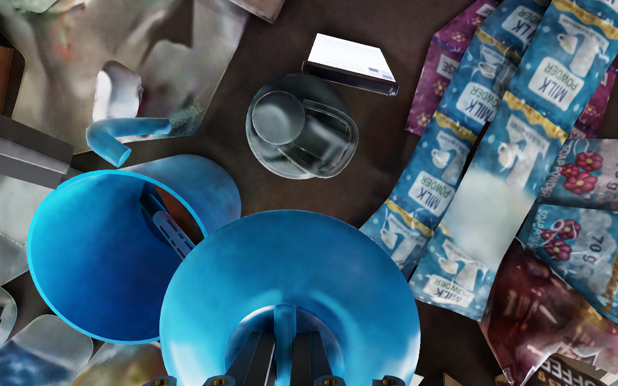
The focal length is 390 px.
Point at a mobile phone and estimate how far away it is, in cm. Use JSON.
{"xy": [328, 56], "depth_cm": 31.1}
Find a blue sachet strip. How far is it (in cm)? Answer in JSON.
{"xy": [495, 199], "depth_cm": 36.6}
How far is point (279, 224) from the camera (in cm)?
19.3
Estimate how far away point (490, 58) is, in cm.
38.1
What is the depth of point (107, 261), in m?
0.36
